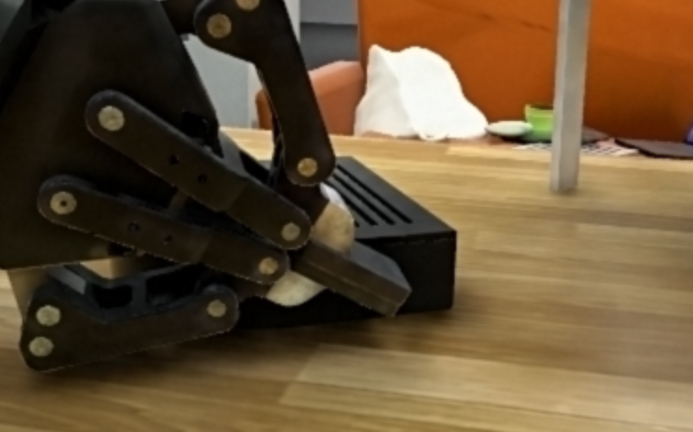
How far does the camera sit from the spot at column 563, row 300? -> 305 mm.
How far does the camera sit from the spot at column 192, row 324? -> 244 mm.
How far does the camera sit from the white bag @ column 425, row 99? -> 2191 mm.
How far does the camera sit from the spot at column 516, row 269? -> 337 mm.
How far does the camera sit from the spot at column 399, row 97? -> 2189 mm.
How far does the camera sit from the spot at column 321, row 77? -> 2124 mm.
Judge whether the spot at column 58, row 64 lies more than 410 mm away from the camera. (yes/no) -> No.
